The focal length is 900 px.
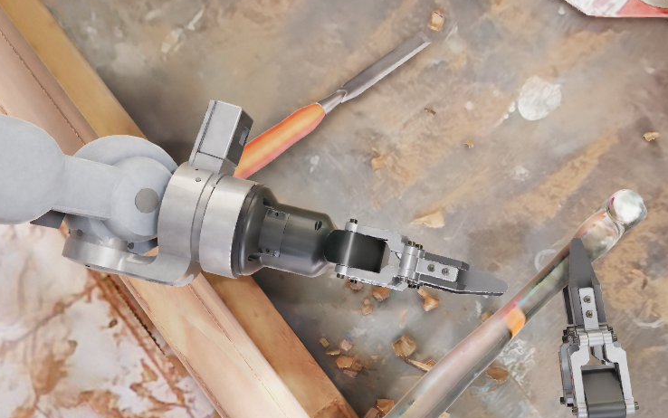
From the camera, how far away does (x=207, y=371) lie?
49.06 inches

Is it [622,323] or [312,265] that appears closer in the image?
[312,265]

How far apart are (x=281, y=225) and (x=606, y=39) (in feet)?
1.373

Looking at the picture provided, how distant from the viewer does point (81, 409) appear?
1.523 meters

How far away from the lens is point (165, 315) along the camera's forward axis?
1.286 metres

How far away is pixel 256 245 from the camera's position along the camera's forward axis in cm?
65.1

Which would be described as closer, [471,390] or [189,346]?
[471,390]

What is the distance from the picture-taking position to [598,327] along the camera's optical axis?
606mm

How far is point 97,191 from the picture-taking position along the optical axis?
643mm

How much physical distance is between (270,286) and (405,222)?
0.136 meters

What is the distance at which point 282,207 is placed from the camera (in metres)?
0.664

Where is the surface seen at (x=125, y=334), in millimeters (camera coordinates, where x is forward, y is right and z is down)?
(1557, -361, 217)

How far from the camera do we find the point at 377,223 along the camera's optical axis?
2.703 ft

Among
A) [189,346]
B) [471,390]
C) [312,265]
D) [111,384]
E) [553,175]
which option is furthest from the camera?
[111,384]

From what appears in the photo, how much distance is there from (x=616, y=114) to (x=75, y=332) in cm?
104.8

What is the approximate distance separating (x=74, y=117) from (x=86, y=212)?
247mm

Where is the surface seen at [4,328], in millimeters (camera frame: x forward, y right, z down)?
(1557, -569, 208)
